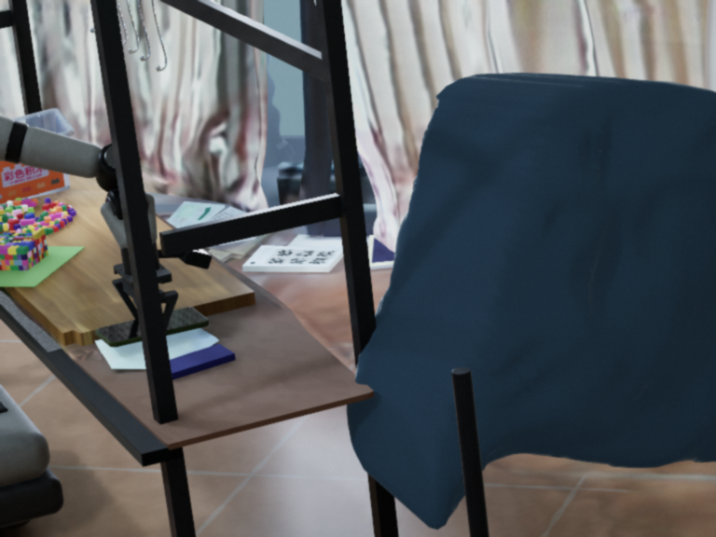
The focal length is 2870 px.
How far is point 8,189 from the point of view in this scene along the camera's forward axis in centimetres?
522.9

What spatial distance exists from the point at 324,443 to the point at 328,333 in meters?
0.569

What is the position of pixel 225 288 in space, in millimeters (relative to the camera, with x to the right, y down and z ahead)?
(-215, 33, 4661)

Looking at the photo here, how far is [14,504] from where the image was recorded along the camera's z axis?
192.15 inches

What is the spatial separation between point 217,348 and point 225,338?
7.1 centimetres

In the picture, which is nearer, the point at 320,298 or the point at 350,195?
the point at 350,195

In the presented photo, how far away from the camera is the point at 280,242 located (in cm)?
630.8

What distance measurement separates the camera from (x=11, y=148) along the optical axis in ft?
14.499

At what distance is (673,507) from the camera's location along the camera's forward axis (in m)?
4.760

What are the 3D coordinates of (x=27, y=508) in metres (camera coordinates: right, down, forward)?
(-0.562, 0.409, 4.891)

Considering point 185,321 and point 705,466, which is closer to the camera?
point 185,321

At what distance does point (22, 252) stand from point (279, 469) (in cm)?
62.9

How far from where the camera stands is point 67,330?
4.558 m

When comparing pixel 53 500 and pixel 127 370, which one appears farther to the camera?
pixel 53 500

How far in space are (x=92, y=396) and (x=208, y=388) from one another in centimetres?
18.1

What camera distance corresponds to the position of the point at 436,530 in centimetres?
478.1

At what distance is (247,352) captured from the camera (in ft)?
14.539
